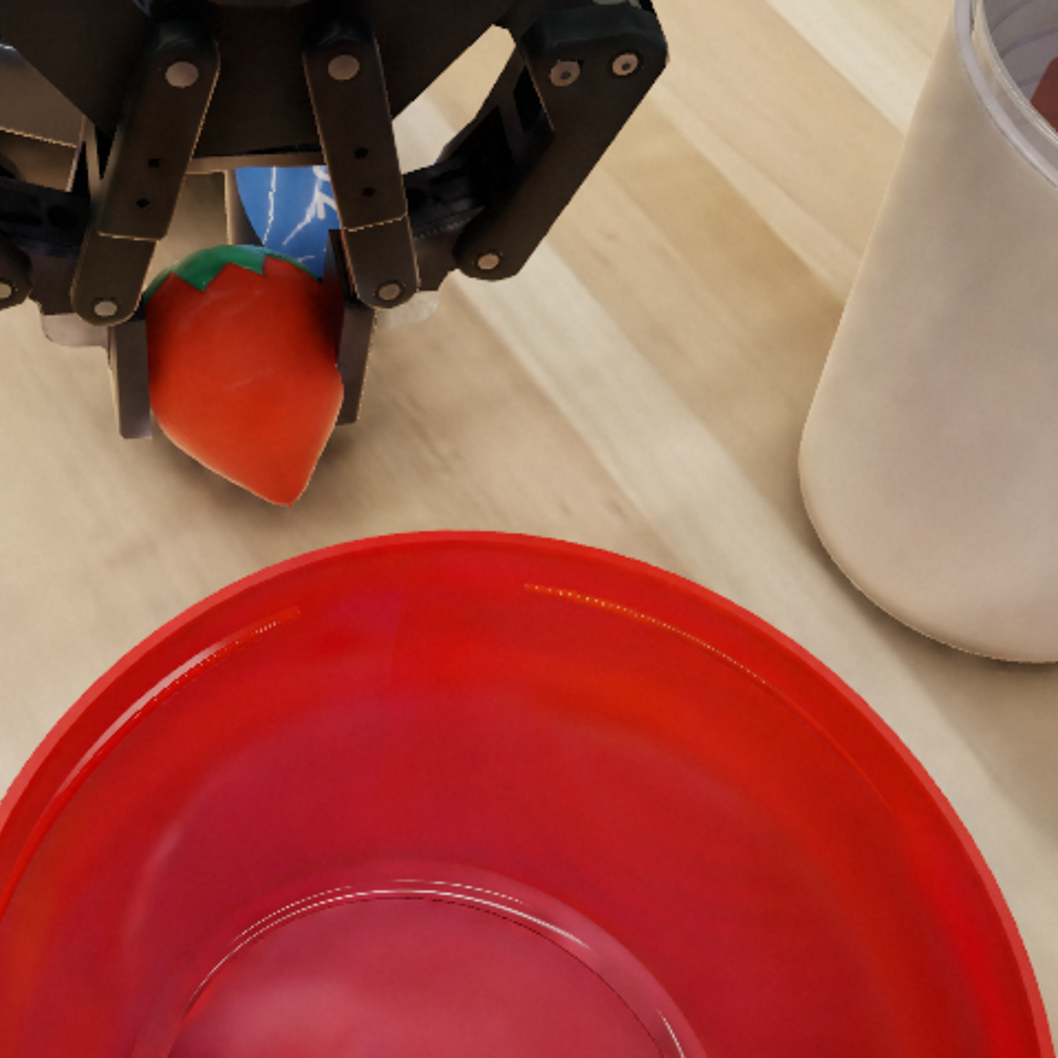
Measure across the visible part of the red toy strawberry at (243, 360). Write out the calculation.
Physical size ≈ 4.8 cm
Edge pixels: (237, 245), (252, 493)
Size in pixels = √((252 - 237)² + (493 - 245)²) = 248 px
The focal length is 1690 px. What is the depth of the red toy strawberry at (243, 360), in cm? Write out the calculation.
Depth = focal length × physical size / size in pixels = 1690 × 4.8 / 248 = 32.7 cm
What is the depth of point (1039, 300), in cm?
26.1
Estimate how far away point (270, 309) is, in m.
0.320
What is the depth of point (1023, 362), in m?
0.271
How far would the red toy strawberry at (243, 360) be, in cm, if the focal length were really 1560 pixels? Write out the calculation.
Depth = focal length × physical size / size in pixels = 1560 × 4.8 / 248 = 30.2 cm
